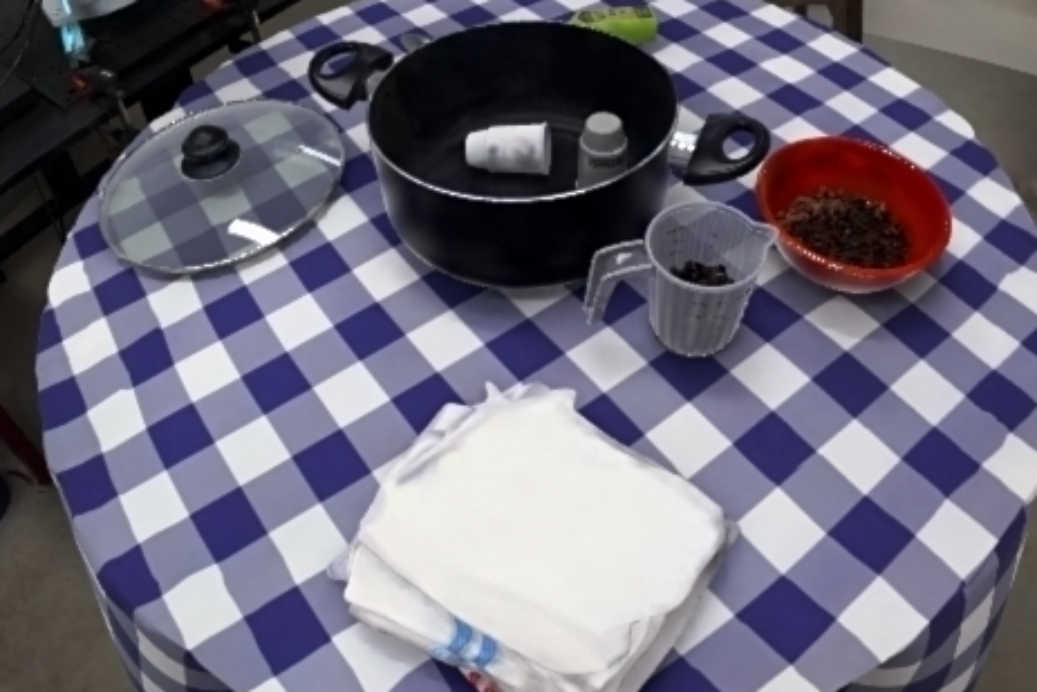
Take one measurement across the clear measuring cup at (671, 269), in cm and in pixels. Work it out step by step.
Real size ≈ 10.2 cm
Opposite edges: (607, 247), (750, 296)
Size in pixels = √((750 - 607)² + (296 - 247)²) = 151 px
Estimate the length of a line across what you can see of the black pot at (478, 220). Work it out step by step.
Real size ≈ 28.6 cm
Opposite edges: (378, 173), (763, 123)
Size in pixels = √((763 - 378)² + (173 - 123)²) = 388 px
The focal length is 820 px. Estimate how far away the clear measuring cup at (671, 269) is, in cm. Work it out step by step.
Distance from the camera = focal length × real size / size in pixels = 820 × 10.2 / 151 = 55.4 cm
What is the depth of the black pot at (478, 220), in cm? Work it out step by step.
Distance from the camera = focal length × real size / size in pixels = 820 × 28.6 / 388 = 60.4 cm
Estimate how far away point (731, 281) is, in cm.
58.6
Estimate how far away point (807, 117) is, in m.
0.777
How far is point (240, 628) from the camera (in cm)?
44.8
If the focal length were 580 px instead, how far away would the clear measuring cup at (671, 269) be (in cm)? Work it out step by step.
Distance from the camera = focal length × real size / size in pixels = 580 × 10.2 / 151 = 39.2 cm
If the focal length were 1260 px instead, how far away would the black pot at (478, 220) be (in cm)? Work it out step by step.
Distance from the camera = focal length × real size / size in pixels = 1260 × 28.6 / 388 = 92.9 cm
